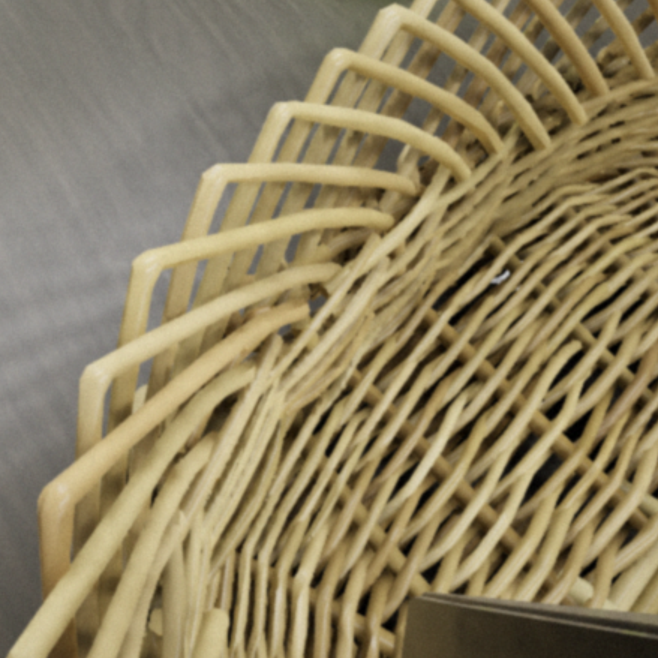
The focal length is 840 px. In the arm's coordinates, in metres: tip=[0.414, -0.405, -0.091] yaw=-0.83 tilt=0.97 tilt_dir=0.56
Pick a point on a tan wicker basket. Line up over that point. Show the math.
Tan wicker basket: at (128, 612)
Where the gripper would land: (117, 638)
Offset right in the image ≈ 0.001 m
Offset up in the image ≈ 0.003 m
Image right, in the arm's axes = (cos(yaw), sin(yaw)) = (cos(-0.83), sin(-0.83)) = (0.675, -0.738)
Image up, in the arm's axes = (-sin(yaw), cos(yaw)) = (0.738, 0.675)
Move = offset right × image right + offset up × image up = 0.001 × (0.675, -0.738) + 0.003 × (0.738, 0.675) = (0.003, 0.001) m
Goal = tip + move = (0.414, -0.405) + (0.003, 0.001) = (0.417, -0.404) m
Length of the move = √(0.003² + 0.001²) = 0.003 m
Already lined up (within 0.02 m)? 0.003 < 0.02, so yes
